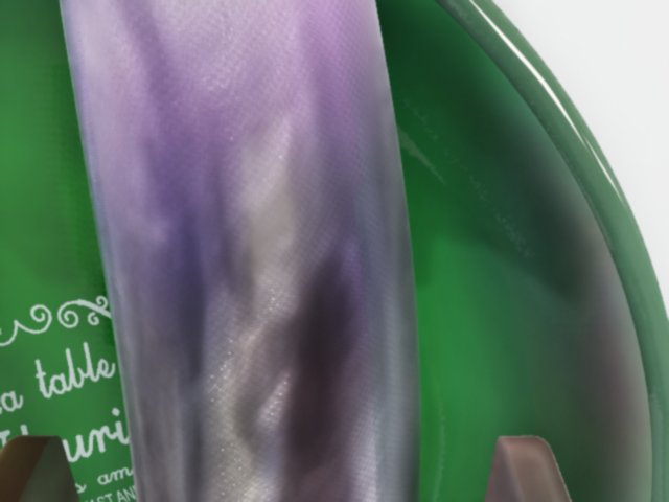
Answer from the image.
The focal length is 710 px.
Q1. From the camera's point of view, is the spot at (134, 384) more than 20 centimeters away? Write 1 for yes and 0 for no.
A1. 0

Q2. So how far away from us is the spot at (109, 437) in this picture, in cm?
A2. In camera coordinates, the spot at (109, 437) has a depth of 14.2 centimeters.

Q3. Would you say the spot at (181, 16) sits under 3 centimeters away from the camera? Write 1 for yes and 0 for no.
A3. 0

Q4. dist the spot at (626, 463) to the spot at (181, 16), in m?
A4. The spot at (626, 463) and the spot at (181, 16) sit about 0.098 meters from each other.

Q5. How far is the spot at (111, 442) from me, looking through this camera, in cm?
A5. Measured from the camera, the spot at (111, 442) is 14.2 centimeters away.

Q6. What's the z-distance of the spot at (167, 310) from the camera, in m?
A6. Seen from the camera, the spot at (167, 310) lies at a depth of 0.073 meters.

